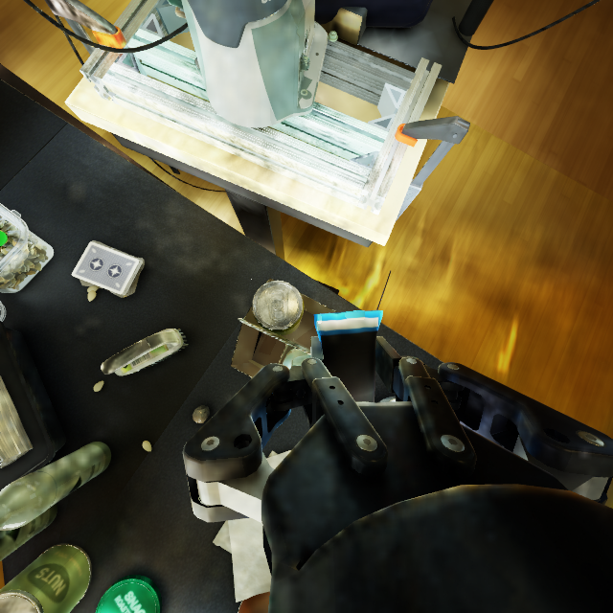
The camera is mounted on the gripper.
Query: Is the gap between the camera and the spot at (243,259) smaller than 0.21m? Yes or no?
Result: no
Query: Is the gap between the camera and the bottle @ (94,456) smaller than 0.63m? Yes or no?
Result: yes
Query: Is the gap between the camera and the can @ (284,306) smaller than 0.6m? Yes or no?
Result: yes
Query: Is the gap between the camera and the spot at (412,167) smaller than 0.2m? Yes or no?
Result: no
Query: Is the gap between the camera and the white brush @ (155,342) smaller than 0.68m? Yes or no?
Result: yes
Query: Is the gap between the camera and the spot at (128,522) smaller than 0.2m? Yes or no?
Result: no
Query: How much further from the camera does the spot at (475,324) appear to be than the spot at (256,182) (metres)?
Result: 0.803m
